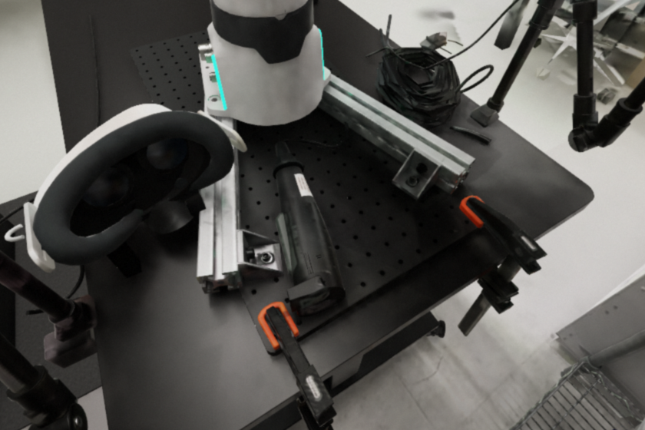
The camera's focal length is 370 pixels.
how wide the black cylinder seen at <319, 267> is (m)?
0.052
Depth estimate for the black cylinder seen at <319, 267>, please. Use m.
0.357
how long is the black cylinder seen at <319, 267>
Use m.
0.172
